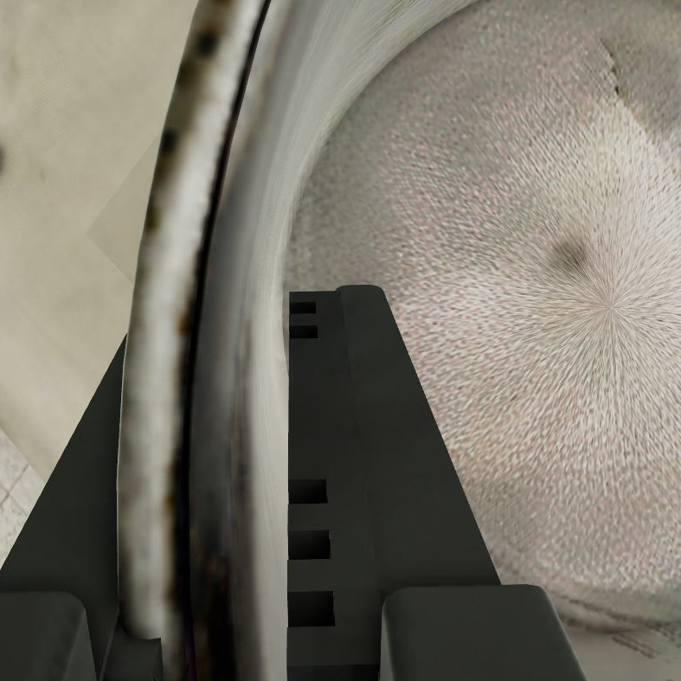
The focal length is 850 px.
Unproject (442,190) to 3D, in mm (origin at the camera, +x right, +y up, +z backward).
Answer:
(19, 28, -157)

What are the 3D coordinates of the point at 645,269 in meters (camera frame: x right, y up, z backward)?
(0.058, 0.014, -0.163)

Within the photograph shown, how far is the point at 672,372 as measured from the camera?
0.165 m

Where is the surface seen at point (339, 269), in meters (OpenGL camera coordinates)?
(0.000, 0.013, -0.156)

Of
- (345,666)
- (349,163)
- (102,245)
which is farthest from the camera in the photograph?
(102,245)

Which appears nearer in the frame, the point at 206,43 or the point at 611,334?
the point at 206,43

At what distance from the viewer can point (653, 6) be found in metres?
0.158

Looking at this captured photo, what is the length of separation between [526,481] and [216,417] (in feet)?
0.442

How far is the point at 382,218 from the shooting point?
0.156 m

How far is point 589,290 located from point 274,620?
114mm

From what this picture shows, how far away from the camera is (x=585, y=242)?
161mm

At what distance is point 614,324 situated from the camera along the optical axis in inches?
6.42

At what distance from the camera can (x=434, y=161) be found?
0.156m

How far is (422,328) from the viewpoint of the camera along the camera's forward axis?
0.159 metres

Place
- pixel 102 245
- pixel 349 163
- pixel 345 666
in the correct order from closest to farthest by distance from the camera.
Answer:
pixel 345 666 < pixel 349 163 < pixel 102 245

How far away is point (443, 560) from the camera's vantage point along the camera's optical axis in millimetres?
39

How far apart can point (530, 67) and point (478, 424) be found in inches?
2.65

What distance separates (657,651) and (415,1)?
4.88 inches

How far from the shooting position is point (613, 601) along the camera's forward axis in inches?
6.63

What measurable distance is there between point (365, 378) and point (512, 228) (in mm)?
112

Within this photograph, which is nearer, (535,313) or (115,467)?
(115,467)

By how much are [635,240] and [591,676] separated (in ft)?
0.260
